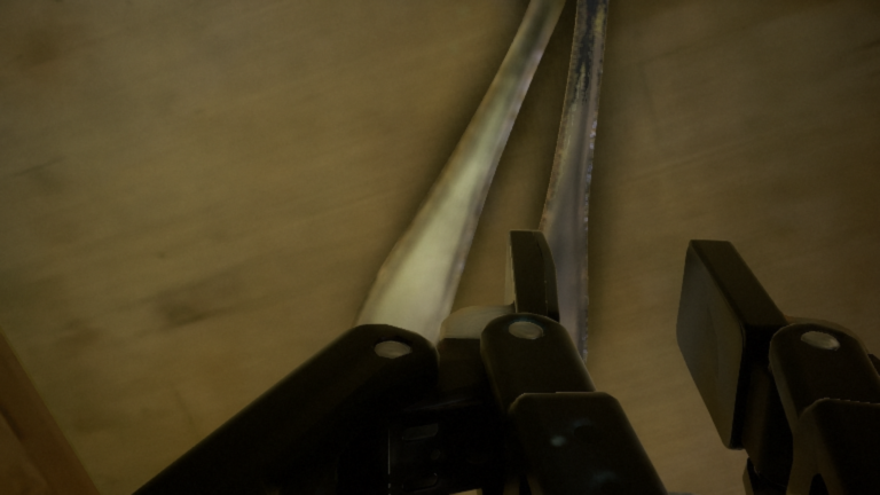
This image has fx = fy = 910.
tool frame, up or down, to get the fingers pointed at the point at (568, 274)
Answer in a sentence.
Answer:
For pointing at the point at (568, 274), the required vertical shift in the gripper frame is down.
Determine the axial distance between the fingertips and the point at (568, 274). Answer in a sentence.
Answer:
Projected onto the approach axis, the distance from the fingertips to the point at (568, 274) comes to 5.7 centimeters.
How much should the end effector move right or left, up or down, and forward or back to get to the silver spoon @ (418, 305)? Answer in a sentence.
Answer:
For the jaws to reach the silver spoon @ (418, 305), they need to travel 3.9 centimeters to the left, 3.7 centimeters down and 6.1 centimeters forward.
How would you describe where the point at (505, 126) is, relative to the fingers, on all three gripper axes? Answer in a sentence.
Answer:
To land the fingertips on the point at (505, 126), translate the gripper 1.8 centimeters to the left, 1.4 centimeters up and 5.4 centimeters forward.
